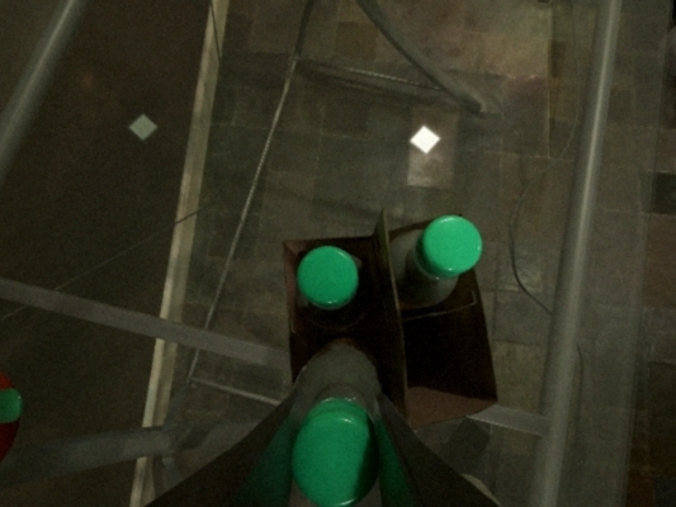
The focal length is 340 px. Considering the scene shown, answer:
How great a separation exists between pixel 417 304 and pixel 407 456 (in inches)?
5.49

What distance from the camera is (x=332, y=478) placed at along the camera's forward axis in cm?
9.1

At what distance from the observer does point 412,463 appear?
0.061 meters

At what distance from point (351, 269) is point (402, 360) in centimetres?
4.1

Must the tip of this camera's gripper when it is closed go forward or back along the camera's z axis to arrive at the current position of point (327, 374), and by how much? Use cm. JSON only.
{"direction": "forward", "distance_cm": 3.9}

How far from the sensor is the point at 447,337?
0.877 ft

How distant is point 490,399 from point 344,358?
0.092m

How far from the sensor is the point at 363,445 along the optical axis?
9.3cm

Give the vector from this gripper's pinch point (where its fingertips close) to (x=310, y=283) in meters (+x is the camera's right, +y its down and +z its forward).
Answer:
(-0.010, -0.036, 0.027)

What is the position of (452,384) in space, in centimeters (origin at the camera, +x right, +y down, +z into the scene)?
(8.2, 9.4, 23.6)

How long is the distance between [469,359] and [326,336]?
0.124m

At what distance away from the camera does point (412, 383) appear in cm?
27.3

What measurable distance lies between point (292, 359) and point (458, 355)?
0.127m

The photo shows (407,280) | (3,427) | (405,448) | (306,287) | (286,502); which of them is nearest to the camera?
(405,448)

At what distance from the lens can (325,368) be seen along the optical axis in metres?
0.152

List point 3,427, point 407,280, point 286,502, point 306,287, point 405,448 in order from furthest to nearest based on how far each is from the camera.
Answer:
point 3,427
point 407,280
point 306,287
point 286,502
point 405,448

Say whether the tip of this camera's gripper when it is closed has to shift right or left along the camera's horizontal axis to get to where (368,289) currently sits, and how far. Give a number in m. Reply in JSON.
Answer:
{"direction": "right", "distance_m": 0.019}

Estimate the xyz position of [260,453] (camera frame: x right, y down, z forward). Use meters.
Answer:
(-0.015, 0.040, 0.067)

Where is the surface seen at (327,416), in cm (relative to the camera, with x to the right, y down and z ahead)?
(-0.3, 4.7, 9.6)

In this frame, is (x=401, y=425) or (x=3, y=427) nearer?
(x=401, y=425)

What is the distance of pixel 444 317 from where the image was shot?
10.43 inches

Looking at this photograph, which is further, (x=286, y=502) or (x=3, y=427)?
(x=3, y=427)

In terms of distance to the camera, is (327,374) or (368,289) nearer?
(327,374)

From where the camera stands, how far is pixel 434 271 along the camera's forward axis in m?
0.146

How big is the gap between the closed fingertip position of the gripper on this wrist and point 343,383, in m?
0.036

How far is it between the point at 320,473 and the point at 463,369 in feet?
0.565

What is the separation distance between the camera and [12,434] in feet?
0.927
